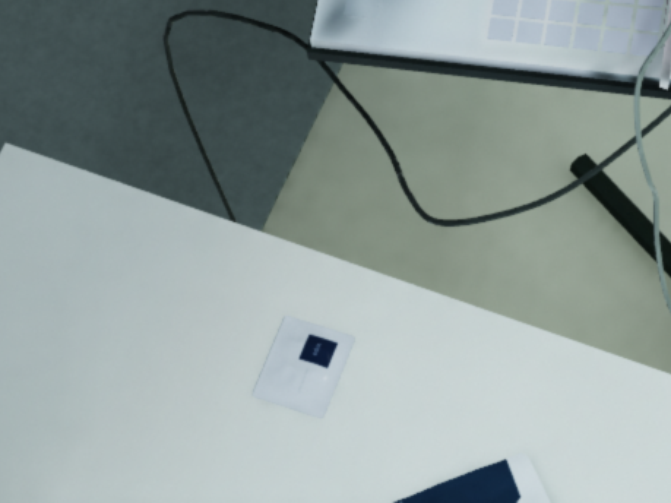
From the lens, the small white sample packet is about 2.12 metres away.
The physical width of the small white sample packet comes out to 0.05 metres.
